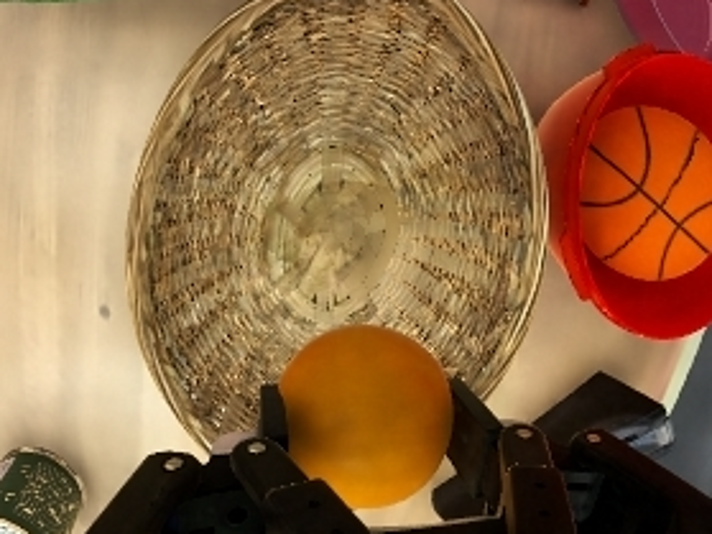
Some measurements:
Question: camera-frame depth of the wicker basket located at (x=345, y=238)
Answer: 25.6 cm

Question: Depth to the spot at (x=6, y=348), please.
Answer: 26.0 cm

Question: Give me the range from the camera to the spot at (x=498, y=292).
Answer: 23.2 cm

